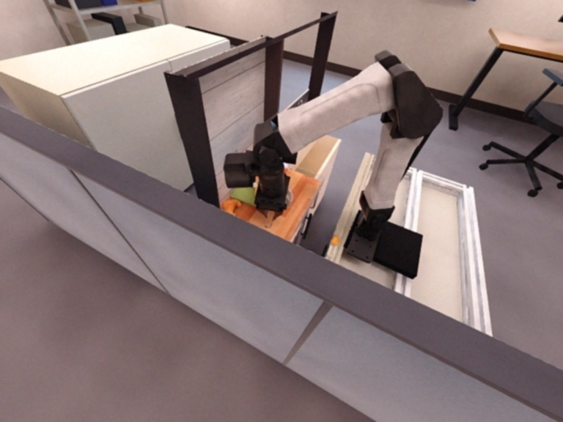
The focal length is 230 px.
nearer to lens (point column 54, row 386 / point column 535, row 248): Point column 54, row 386.
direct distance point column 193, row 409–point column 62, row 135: 0.93 m.
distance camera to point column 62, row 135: 0.52 m.
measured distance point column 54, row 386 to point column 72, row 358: 0.08 m.
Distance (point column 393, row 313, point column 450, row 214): 0.72 m.
